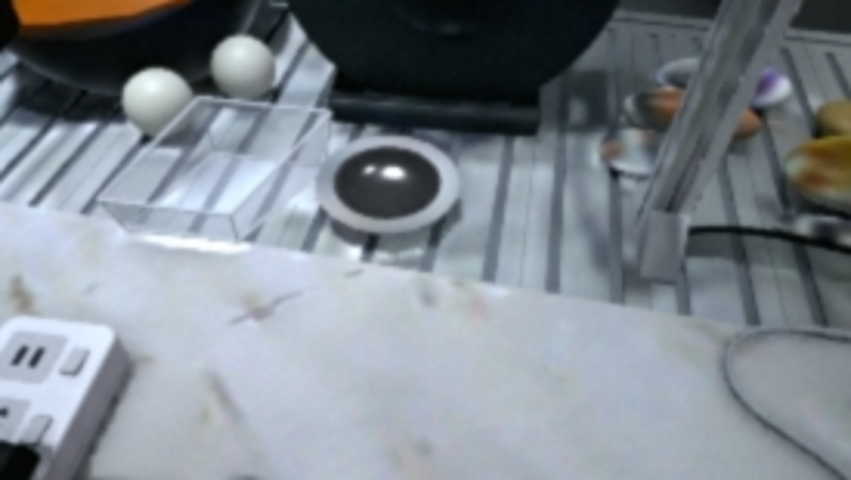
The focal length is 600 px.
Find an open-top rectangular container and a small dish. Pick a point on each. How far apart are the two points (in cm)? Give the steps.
Open-top rectangular container: pixel (208, 156), depth ≈ 50.8 cm
Small dish: pixel (348, 184), depth ≈ 48.0 cm
Offset across the image ≈ 12.3 cm
Depth offset = 50.8 - 48.0 = 2.8 cm
Distance = √(offset across the image² + depth offset²) = √(12.3² + 2.8²) = 12.6 cm
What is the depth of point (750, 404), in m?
0.361
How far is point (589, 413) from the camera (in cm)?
36.3
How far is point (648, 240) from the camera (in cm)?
42.7
